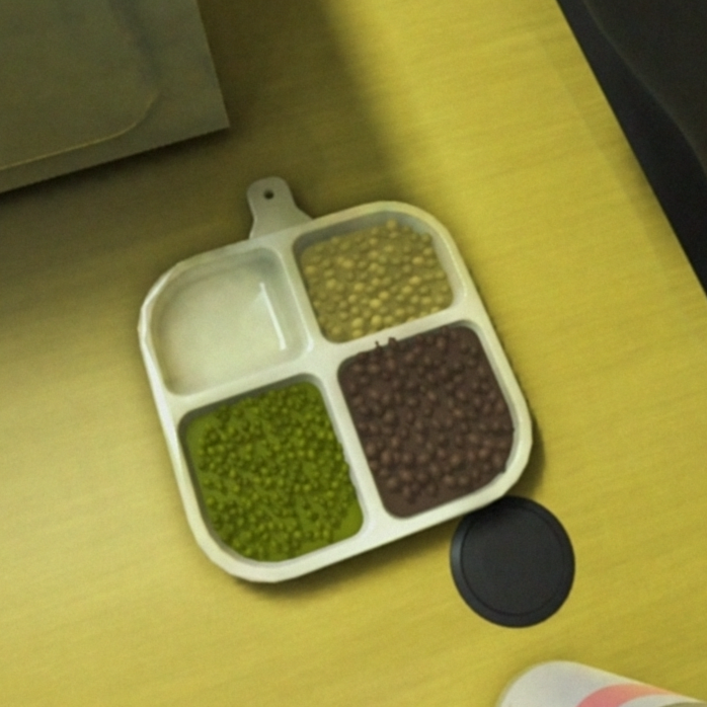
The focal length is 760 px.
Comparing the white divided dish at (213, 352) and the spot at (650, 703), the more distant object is the white divided dish at (213, 352).
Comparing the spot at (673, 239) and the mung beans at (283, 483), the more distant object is the spot at (673, 239).
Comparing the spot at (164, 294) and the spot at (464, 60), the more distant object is the spot at (464, 60).
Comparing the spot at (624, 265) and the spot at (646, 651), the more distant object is the spot at (624, 265).
